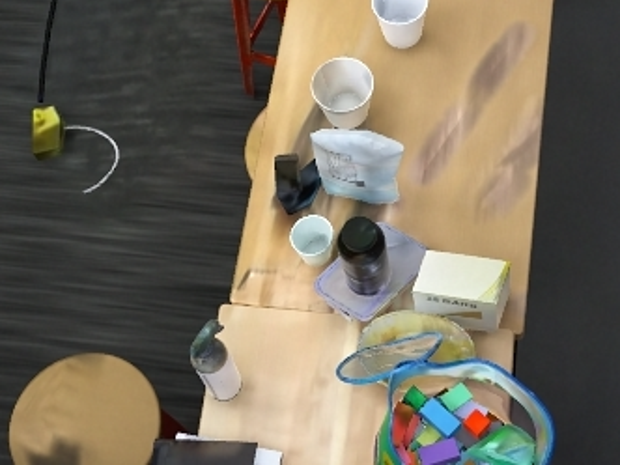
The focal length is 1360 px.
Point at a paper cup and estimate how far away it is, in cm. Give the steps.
Location: (340, 79)
Opposite edges: (311, 93), (371, 93)
Size in pixels = 371 - 311 = 60 px
Actual size: about 13.2 cm
Distance from the camera = focal length * actual size / size in pixels = 1360 * 13.2 / 60 = 299.2 cm
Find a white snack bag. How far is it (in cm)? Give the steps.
Location: (363, 172)
Opposite edges: (315, 162), (397, 169)
Size in pixels = sqrt((397 - 315)^2 + (169 - 162)^2) = 82 px
Actual size: about 17.4 cm
Distance from the camera = focal length * actual size / size in pixels = 1360 * 17.4 / 82 = 288.6 cm
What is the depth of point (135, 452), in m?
2.978
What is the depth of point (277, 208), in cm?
287.1
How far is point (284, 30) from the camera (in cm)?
308.0
